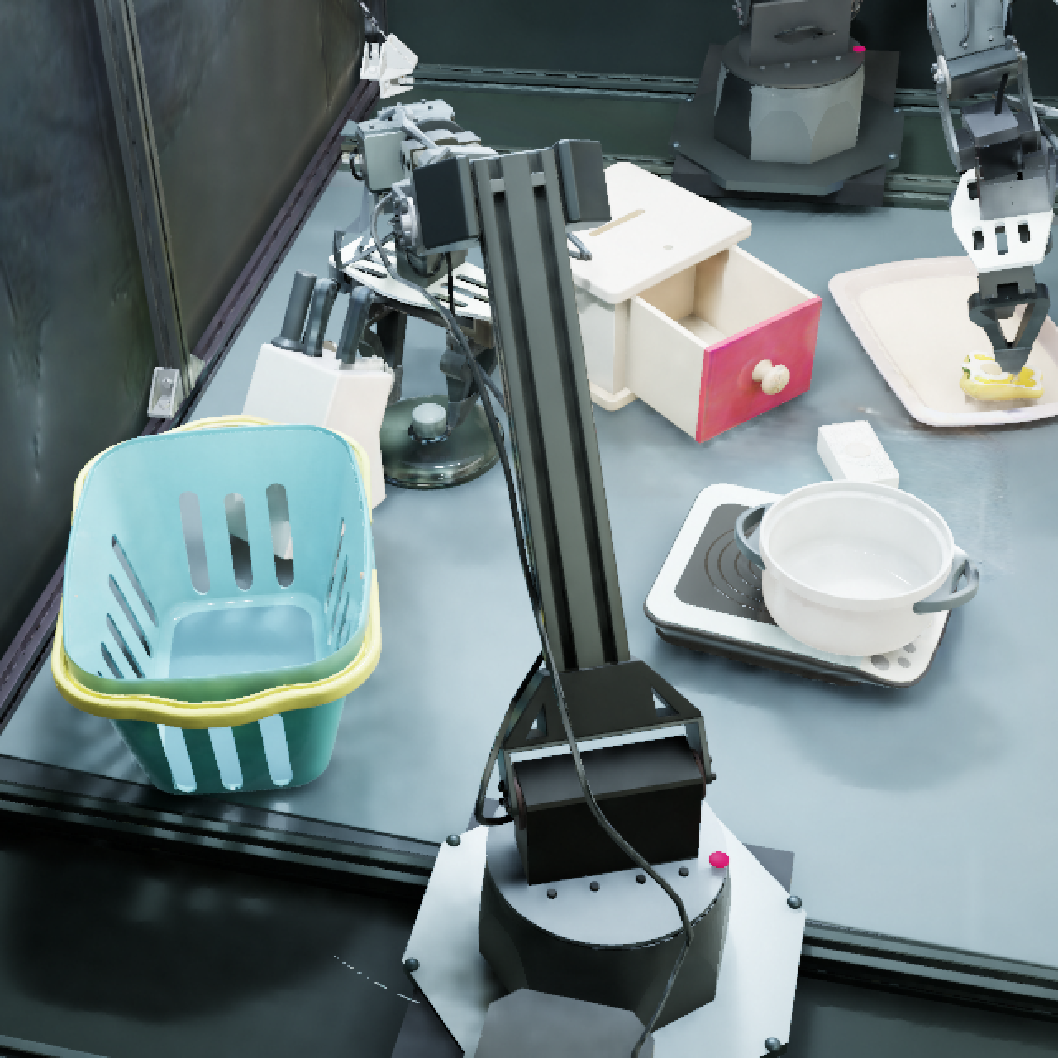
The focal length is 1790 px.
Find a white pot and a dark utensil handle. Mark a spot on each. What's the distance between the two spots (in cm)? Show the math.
White pot: pixel (815, 554), depth ≈ 118.4 cm
Dark utensil handle: pixel (346, 361), depth ≈ 123.2 cm
Offset across the image ≈ 33.8 cm
Depth offset = 123.2 - 118.4 = 4.8 cm
Distance = √(offset across the image² + depth offset²) = √(33.8² + 4.8²) = 34.1 cm
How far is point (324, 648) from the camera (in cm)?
120.9
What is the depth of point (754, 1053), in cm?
90.5
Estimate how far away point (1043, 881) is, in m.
1.01
